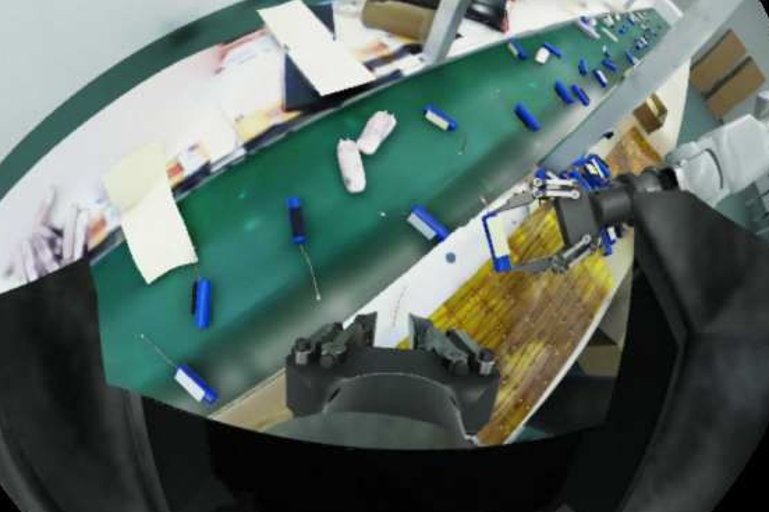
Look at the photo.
tool tip to the dark navy panel at (307, 91) along axis - 25.3 centimetres.
measured fingertip distance to the pale pink pouch at (346, 148) - 31.7 centimetres.
the grey metal post at (630, 96) left/right of gripper - Right.
the dark navy panel at (307, 91) left/right of gripper - Left.
wrist image vertical delta from the tool axis to the pale yellow sheet at (145, 223) - Up: 7.0 centimetres.
the grey metal post at (630, 96) forward offset from fingertips along the approach axis - 9.9 centimetres.
